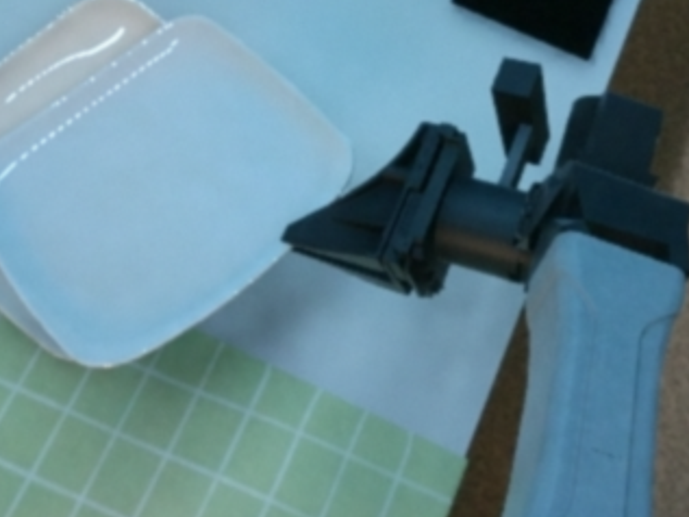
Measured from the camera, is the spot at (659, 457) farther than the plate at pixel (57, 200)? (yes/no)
Yes
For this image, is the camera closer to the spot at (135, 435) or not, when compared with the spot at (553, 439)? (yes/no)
No
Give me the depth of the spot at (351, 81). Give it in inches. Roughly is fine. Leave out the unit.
29
